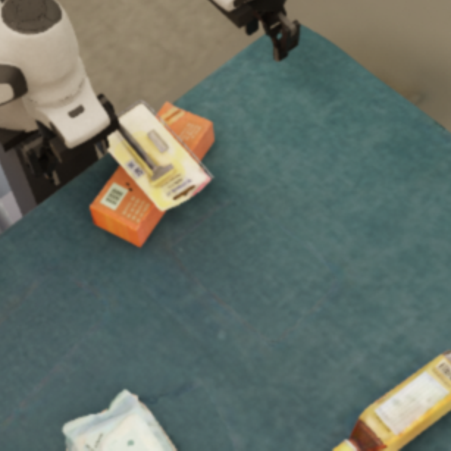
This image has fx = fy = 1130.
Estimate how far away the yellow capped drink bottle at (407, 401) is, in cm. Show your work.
Physical size ≈ 6.5 cm
Endpoints: (396, 386), (427, 427)
Apparent size = √((427 − 396)² + (427 − 386)²) = 51 px
Depth = focal length × physical size / apparent size = 1130 × 6.5 / 51 = 144.0 cm
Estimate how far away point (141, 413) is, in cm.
153.3
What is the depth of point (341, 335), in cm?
161.8
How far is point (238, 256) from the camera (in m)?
1.72
